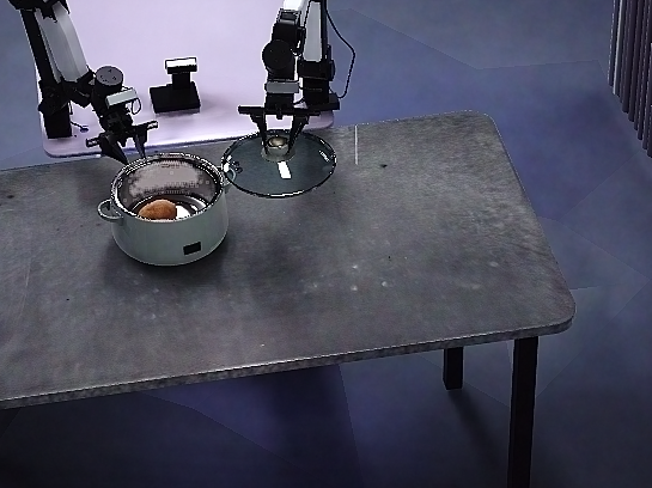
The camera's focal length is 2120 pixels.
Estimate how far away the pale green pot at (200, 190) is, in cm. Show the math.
True size ≈ 26.5 cm
Edges: (100, 203), (227, 214)
Size in the image = √((227 - 100)² + (214 - 203)²) = 127 px
Distance from the camera = focal length × true size / size in the image = 2120 × 26.5 / 127 = 442.4 cm
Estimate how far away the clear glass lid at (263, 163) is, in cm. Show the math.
True size ≈ 23.6 cm
Edges: (221, 163), (335, 163)
Size in the image = 335 - 221 = 114 px
Distance from the camera = focal length × true size / size in the image = 2120 × 23.6 / 114 = 438.9 cm
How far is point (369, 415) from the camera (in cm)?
514.4
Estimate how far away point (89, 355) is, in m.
4.228
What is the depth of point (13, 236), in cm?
454.9
